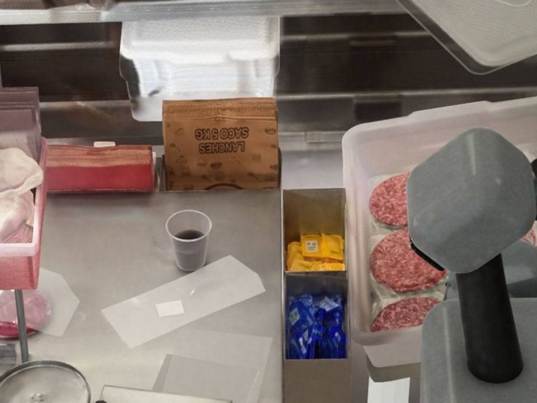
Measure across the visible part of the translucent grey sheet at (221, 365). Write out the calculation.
Real size ≈ 15.0 cm
Edge pixels: (171, 357), (264, 372)
Apparent size = sqrt((264 - 171)^2 + (372 - 357)^2) = 94 px
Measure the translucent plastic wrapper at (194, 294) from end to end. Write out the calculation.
Real size ≈ 25.5 cm
Edge pixels: (115, 329), (252, 270)
Apparent size = sqrt((252 - 115)^2 + (329 - 270)^2) = 149 px
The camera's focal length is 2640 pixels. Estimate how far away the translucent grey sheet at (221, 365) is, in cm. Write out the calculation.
Distance from the camera = focal length * real size / apparent size = 2640 * 15.0 / 94 = 421.3 cm
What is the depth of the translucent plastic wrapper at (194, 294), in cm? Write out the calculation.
Distance from the camera = focal length * real size / apparent size = 2640 * 25.5 / 149 = 451.8 cm
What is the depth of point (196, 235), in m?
4.320
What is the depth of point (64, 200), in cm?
446.8
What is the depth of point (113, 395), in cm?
408.2
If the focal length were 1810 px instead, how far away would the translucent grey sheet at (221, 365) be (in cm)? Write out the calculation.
Distance from the camera = focal length * real size / apparent size = 1810 * 15.0 / 94 = 288.8 cm
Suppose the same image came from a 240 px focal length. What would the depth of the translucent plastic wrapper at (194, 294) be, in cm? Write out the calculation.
Distance from the camera = focal length * real size / apparent size = 240 * 25.5 / 149 = 41.1 cm
